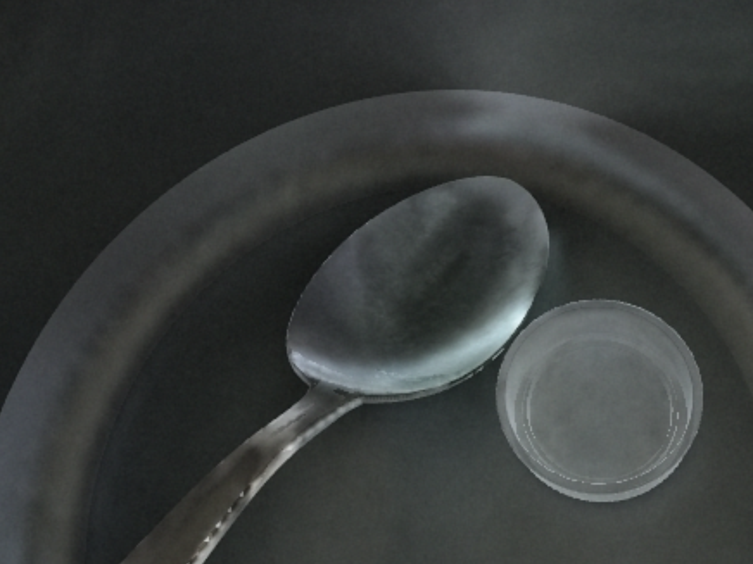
Before the grasp: does the bottle cap fit within a 1.6 cm grip aperture?
Nope

